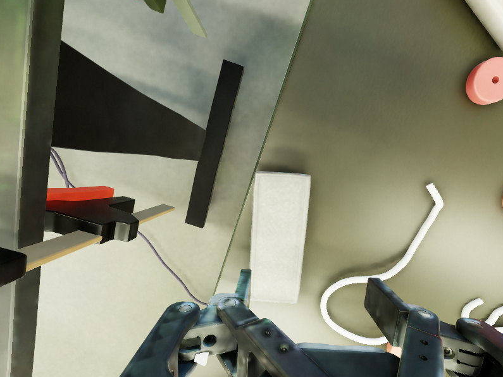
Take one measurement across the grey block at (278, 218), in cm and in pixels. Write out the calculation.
Physical size ≈ 12.5 cm
Endpoints: (273, 302), (282, 172)
Size in pixels = √((282 − 273)² + (302 − 172)²) = 130 px
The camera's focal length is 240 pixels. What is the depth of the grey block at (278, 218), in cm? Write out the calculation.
Depth = focal length × physical size ÷ size in pixels = 240 × 12.5 ÷ 130 = 23.1 cm
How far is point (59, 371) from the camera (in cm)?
116.2
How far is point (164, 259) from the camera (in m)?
1.040
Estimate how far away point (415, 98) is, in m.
0.227
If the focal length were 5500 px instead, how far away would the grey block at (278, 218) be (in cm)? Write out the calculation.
Depth = focal length × physical size ÷ size in pixels = 5500 × 12.5 ÷ 130 = 528.8 cm
